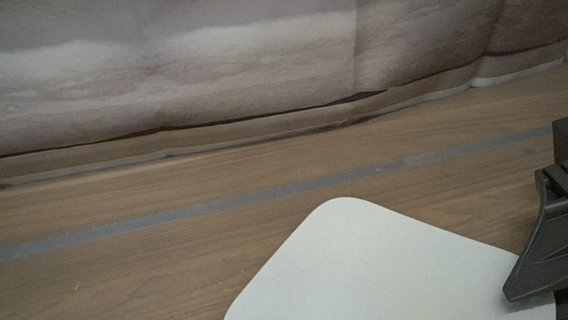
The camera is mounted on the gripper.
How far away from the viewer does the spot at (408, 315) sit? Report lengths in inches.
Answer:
~12.9 inches.
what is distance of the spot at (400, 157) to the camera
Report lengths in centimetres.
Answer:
~51.5 centimetres.
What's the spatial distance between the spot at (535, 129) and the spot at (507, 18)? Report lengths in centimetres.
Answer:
~16.1 centimetres.
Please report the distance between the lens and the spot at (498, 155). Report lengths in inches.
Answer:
~20.2 inches.
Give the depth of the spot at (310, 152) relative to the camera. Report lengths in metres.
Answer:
~0.528 metres.
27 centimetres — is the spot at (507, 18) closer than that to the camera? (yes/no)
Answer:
No.
